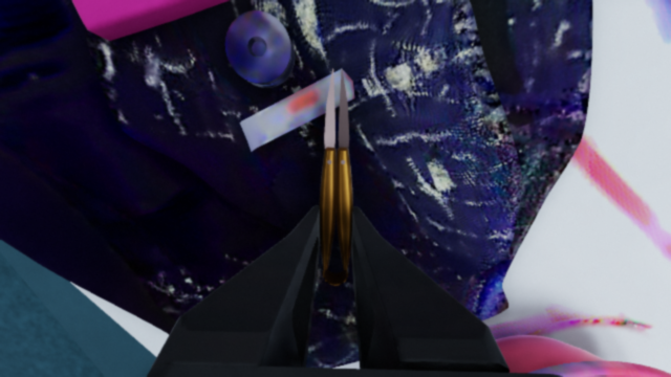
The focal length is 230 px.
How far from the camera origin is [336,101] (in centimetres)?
10.9

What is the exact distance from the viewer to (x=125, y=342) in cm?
110.4

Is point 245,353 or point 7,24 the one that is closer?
point 245,353

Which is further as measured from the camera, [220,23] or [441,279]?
[441,279]

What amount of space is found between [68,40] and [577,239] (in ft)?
1.080

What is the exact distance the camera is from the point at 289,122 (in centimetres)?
11.1

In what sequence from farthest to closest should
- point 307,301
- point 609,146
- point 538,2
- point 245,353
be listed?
point 609,146 → point 538,2 → point 307,301 → point 245,353

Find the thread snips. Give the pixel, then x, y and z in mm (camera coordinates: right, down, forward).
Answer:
(332, 161), at (-1, -12, 101)

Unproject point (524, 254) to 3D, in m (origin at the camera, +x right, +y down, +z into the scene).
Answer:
(0.132, 0.047, 0.159)

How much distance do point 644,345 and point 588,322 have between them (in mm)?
51

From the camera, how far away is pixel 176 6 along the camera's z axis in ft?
0.317

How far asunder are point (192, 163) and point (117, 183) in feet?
0.202

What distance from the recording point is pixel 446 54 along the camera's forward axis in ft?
0.355

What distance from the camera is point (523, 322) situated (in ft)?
0.559

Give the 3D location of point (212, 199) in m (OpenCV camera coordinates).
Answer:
(-0.076, 0.007, 0.141)

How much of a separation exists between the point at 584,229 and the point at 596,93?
8.8cm

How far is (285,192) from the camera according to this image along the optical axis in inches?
4.94

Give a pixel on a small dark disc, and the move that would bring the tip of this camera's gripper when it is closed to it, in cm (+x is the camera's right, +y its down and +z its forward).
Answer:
(261, 63), offset (-3.2, -6.7, -2.1)

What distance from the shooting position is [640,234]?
155 mm
